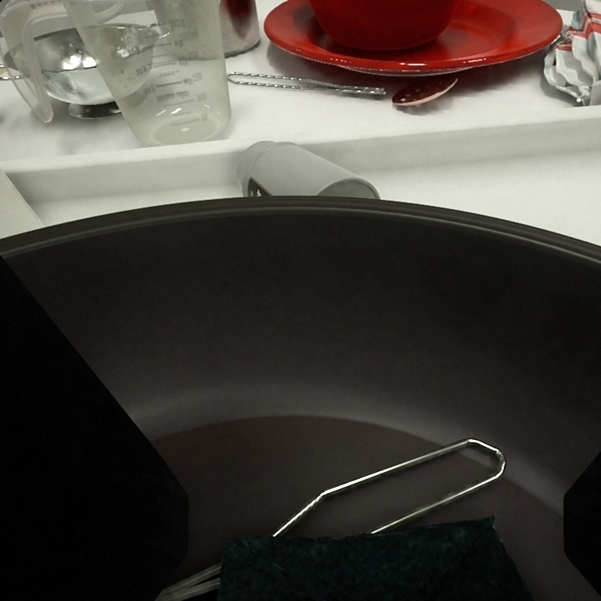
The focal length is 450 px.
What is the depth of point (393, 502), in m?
0.128
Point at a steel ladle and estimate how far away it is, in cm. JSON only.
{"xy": [437, 503], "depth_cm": 12.3}
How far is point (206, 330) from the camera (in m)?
0.151
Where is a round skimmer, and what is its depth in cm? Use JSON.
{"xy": [438, 79], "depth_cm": 33.7}
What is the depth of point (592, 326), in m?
0.121
